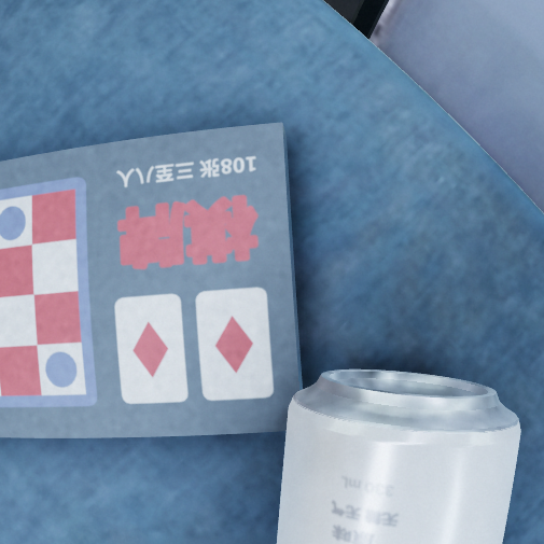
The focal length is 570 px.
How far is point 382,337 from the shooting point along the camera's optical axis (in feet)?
0.607

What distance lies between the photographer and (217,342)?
0.172 m

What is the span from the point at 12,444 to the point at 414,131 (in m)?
0.188

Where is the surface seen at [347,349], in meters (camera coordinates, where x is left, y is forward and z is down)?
(-0.025, 0.186, 0.026)

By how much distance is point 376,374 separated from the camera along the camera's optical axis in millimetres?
172

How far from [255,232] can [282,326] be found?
0.030 meters

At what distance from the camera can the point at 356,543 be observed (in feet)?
0.396

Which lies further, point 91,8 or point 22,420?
point 91,8

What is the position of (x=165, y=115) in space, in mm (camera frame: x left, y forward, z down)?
(39, 197, -56)

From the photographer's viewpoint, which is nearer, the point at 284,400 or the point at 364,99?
the point at 284,400

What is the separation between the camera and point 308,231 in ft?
0.622

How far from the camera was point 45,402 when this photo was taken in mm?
177

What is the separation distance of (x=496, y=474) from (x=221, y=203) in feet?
0.364

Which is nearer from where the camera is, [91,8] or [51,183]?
[51,183]

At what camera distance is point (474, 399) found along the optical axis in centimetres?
12.9

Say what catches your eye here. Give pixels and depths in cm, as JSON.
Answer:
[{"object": "blue white can", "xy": [352, 541], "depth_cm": 12.1}]

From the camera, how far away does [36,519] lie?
19.5 centimetres

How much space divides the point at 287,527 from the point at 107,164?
124 mm
